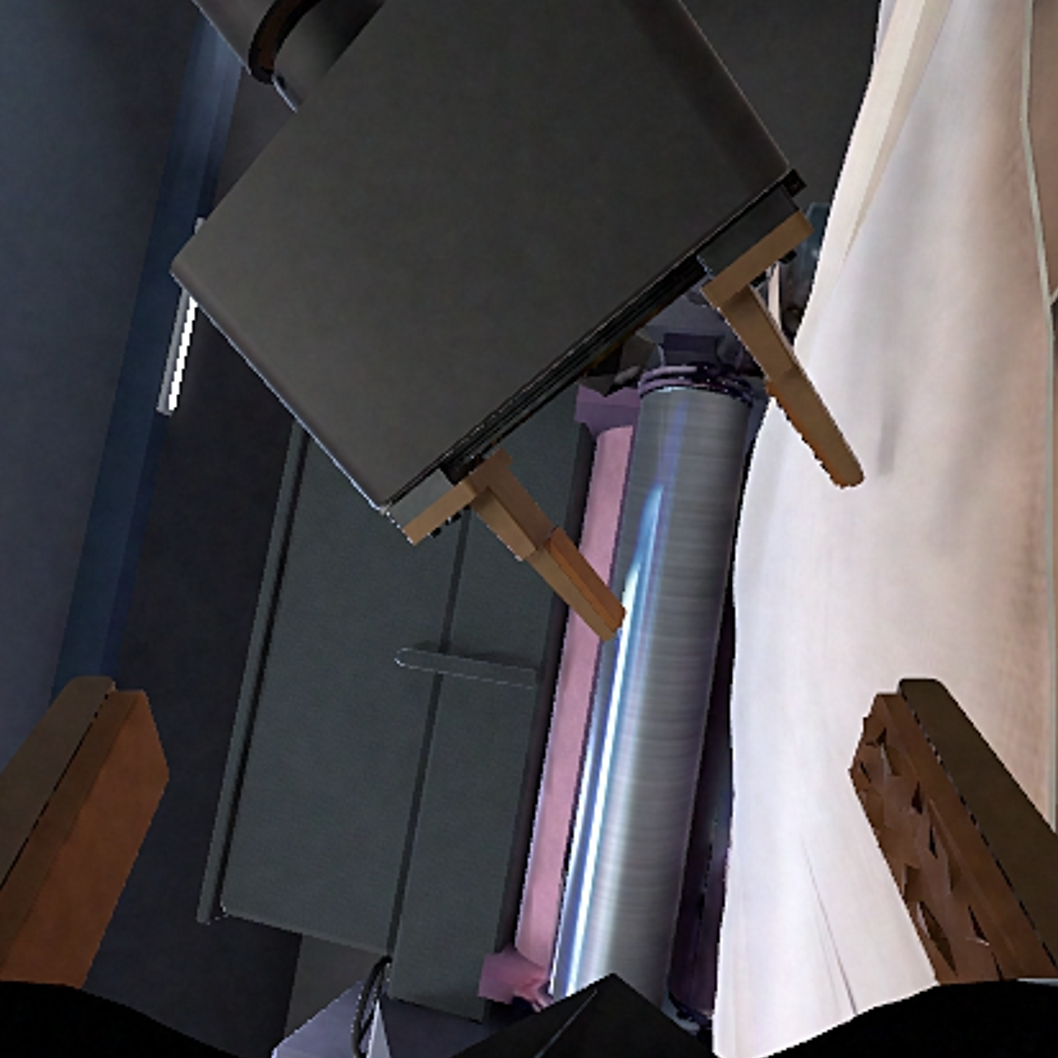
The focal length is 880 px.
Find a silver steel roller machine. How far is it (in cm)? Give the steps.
Location: (646, 813)
Endpoints: (596, 690), (706, 706)
Span in the image = √((706 − 596)² + (706 − 690)²) = 111 px
Real span ≈ 19.0 cm
Distance from the camera = focal length × real span ÷ span in the image = 880 × 19.0 ÷ 111 = 150.6 cm
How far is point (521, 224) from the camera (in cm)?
21.2
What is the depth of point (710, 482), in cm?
151.3
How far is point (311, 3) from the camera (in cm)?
21.6
